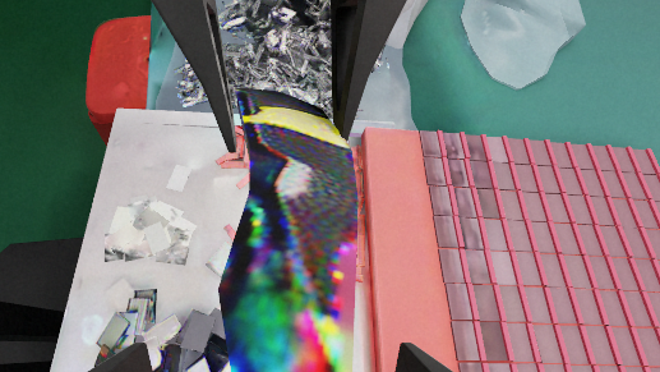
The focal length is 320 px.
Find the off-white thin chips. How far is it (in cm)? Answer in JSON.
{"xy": [129, 242], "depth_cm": 29.7}
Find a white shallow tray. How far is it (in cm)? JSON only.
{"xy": [132, 138], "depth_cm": 33.9}
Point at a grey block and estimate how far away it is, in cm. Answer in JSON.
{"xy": [201, 333], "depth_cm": 25.9}
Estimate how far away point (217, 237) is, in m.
0.303
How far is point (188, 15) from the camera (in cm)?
11.0
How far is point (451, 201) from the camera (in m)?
0.293
